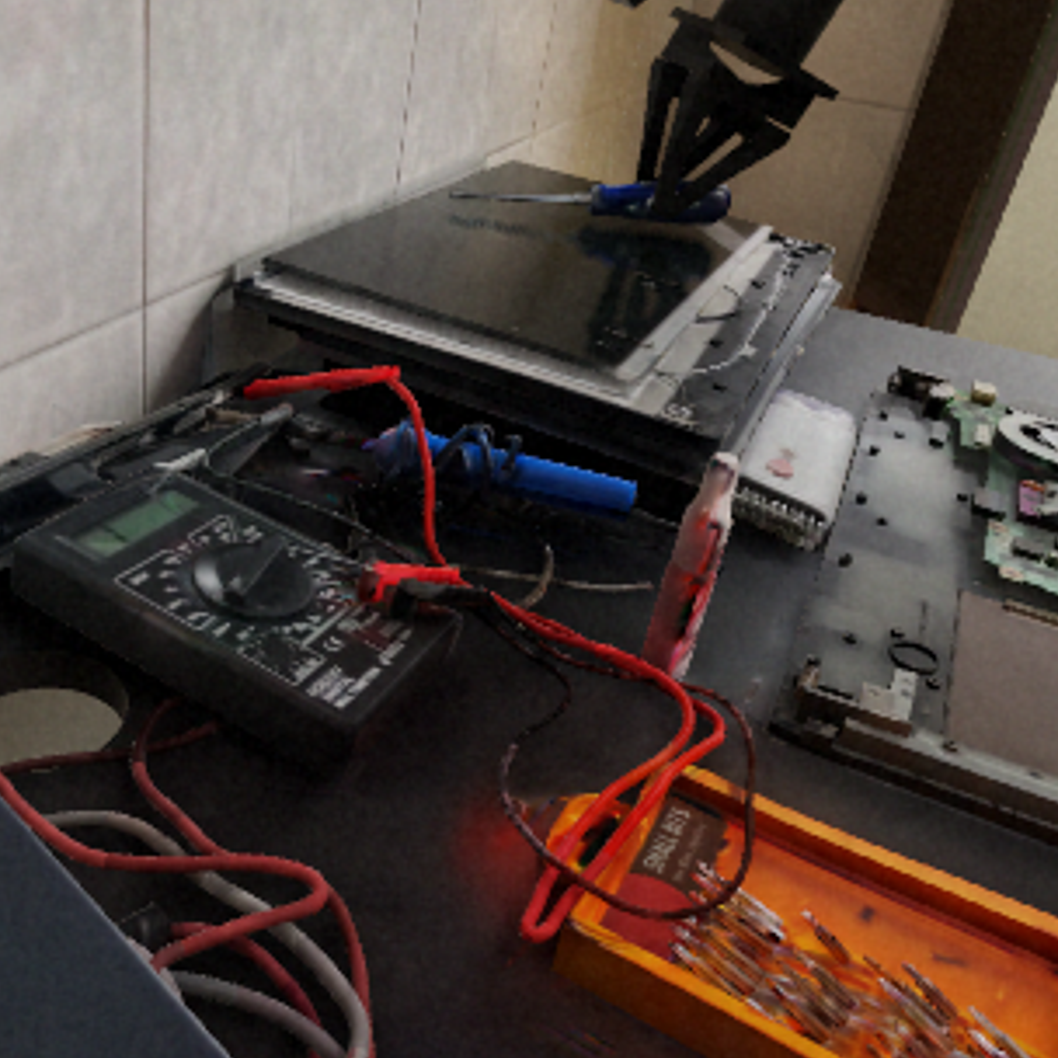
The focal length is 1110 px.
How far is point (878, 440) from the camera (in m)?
0.559
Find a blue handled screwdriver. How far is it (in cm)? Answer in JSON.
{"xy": [635, 196], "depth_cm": 65.5}
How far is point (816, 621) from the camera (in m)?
0.413
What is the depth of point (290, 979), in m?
0.261
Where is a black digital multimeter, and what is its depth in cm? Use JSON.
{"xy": [224, 586], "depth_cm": 34.1}
